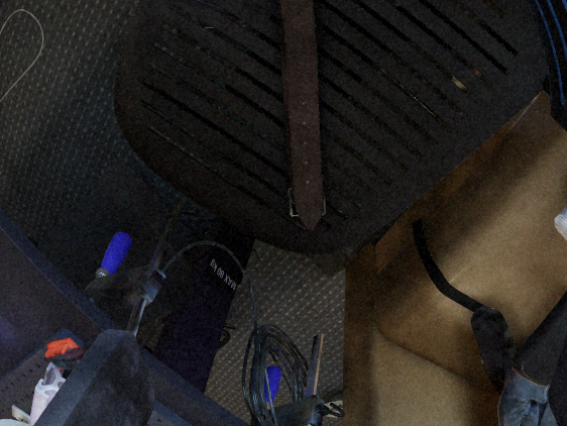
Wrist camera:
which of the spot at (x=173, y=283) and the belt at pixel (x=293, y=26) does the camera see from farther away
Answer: spot at (x=173, y=283)
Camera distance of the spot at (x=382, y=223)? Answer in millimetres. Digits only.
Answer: 548
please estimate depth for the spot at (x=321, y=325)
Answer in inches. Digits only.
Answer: 49.3
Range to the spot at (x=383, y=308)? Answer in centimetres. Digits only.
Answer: 75.9
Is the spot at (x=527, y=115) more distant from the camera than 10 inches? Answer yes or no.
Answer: yes
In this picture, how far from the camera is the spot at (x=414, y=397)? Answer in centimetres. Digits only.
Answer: 65.7
